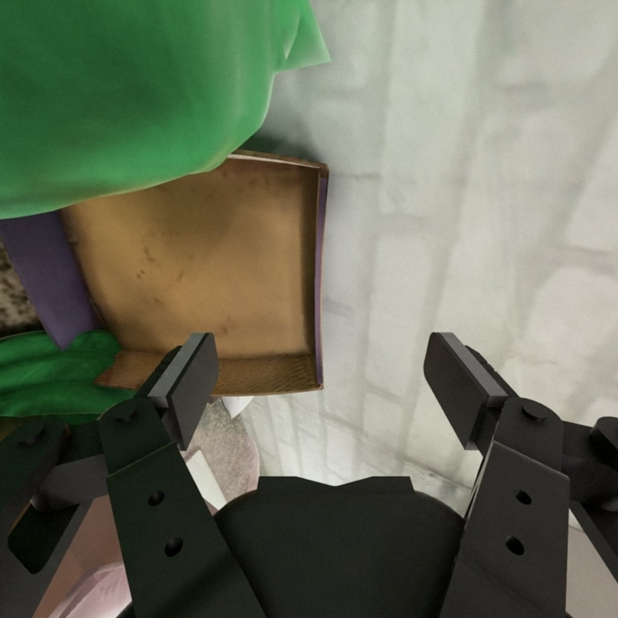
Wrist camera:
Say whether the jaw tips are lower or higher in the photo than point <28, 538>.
Higher

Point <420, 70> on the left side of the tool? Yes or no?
No

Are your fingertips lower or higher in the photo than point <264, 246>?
Lower

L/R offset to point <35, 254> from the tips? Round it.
23 cm to the left

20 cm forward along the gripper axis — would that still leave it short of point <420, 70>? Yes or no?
No

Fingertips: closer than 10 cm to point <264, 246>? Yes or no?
No

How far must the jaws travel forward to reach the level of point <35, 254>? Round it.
13 cm

